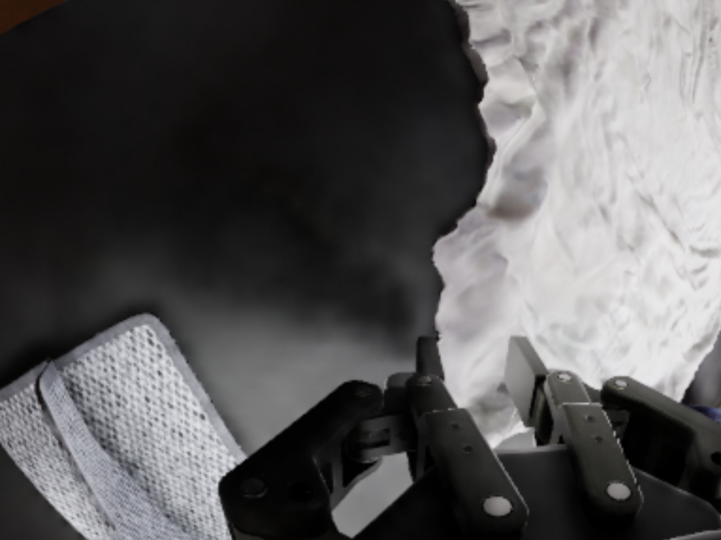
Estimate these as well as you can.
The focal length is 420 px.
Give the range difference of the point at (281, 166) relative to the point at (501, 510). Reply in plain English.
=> By about 77 millimeters.
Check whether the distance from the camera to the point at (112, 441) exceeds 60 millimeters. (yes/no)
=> yes
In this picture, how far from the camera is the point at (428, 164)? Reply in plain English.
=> 158 millimeters.
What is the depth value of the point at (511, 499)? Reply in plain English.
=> The point at (511, 499) sits about 64 millimeters away.
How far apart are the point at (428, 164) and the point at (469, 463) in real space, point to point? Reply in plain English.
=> I get 115 millimeters.
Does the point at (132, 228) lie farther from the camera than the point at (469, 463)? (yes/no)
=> yes
